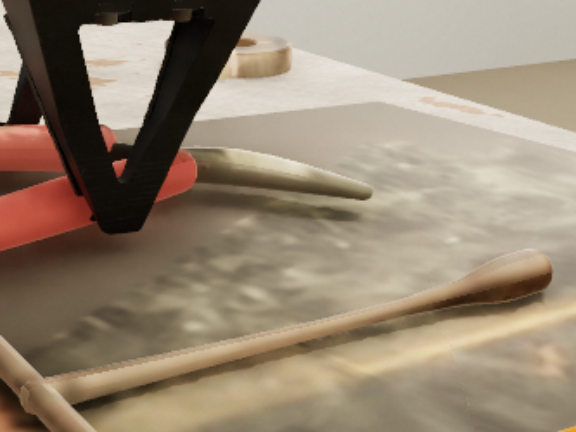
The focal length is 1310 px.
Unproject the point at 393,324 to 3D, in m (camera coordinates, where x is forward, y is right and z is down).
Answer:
(0.326, 0.026, 0.027)

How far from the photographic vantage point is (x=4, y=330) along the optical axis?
314 mm

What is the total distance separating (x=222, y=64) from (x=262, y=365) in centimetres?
9.6

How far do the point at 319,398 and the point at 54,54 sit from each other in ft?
0.362

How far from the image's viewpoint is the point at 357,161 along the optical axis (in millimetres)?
462

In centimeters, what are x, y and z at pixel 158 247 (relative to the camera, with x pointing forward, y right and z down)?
(37.1, -3.6, 0.9)

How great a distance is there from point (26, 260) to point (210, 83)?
6.8 cm

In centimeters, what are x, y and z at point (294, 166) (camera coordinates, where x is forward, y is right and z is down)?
(40.7, 0.2, -1.5)

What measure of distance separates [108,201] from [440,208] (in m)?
0.111

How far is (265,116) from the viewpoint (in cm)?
51.6

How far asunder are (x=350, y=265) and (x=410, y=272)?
17 mm

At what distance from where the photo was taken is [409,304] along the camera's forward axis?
1.061ft

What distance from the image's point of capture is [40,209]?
0.353 meters

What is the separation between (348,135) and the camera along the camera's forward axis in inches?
19.46

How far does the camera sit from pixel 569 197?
432mm

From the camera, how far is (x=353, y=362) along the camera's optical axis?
0.304m

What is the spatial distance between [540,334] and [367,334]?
0.043m

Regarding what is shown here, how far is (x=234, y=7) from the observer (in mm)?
348
